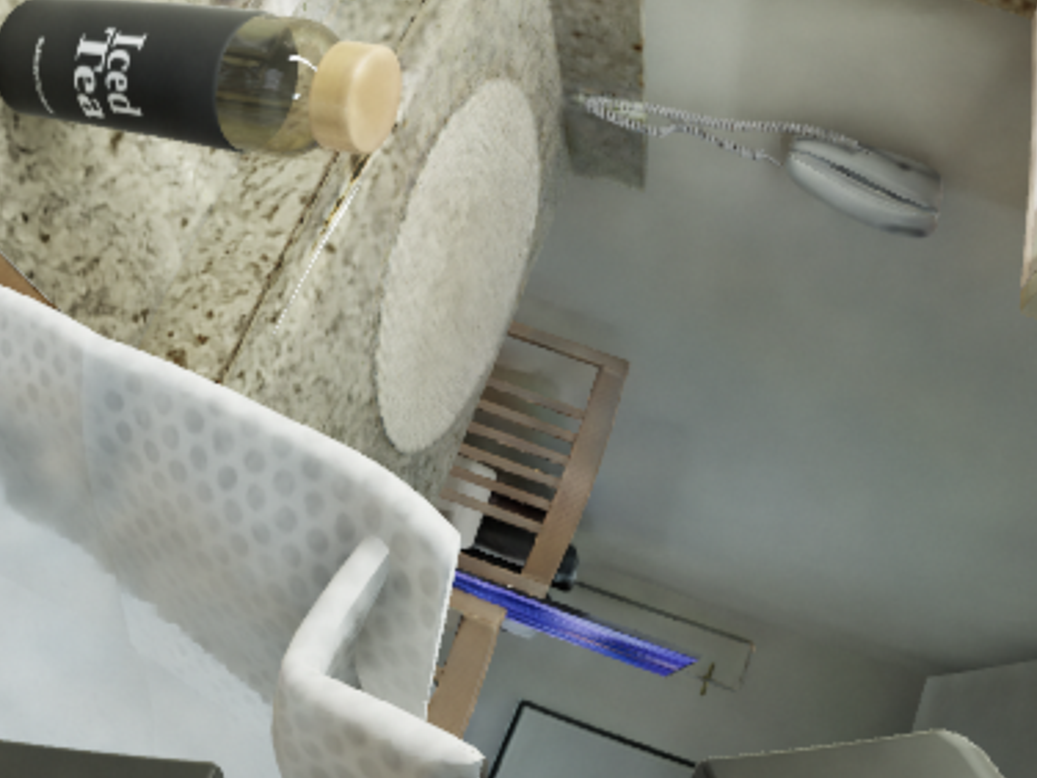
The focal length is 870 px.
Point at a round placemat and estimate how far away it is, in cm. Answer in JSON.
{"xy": [428, 357], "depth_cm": 84.1}
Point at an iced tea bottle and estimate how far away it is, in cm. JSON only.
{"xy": [81, 78], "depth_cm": 39.0}
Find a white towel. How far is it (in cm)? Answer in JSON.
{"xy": [213, 550], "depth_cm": 16.0}
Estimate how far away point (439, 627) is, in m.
0.137
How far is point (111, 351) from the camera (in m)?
0.161
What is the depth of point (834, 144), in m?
0.857
